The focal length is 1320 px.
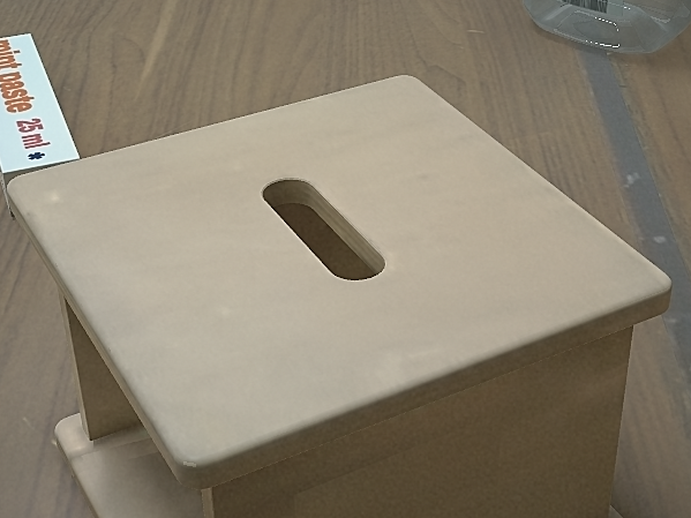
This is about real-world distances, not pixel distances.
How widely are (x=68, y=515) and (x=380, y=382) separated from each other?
0.166 meters

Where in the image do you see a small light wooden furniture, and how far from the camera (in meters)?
[332,420], 0.325 meters

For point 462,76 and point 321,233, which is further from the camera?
point 462,76

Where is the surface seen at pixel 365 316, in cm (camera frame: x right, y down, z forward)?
(0.5, 1.6, 35.6)

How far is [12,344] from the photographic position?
20.85 inches

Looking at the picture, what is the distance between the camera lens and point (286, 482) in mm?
342

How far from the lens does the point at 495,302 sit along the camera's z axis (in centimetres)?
36.0

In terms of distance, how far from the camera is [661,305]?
366 mm

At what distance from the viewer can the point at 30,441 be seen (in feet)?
1.585

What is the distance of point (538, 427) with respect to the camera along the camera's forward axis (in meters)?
0.381

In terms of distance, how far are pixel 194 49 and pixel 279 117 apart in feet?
1.020

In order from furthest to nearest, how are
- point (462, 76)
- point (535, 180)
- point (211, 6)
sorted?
1. point (211, 6)
2. point (462, 76)
3. point (535, 180)

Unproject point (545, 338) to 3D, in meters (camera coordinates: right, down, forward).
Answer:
(0.053, 0.021, 0.349)

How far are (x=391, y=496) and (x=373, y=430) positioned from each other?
28mm

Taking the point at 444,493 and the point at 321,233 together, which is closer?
the point at 444,493

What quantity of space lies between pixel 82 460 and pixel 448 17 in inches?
16.03

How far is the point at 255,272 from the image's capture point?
374mm

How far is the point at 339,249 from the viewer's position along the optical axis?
478 millimetres
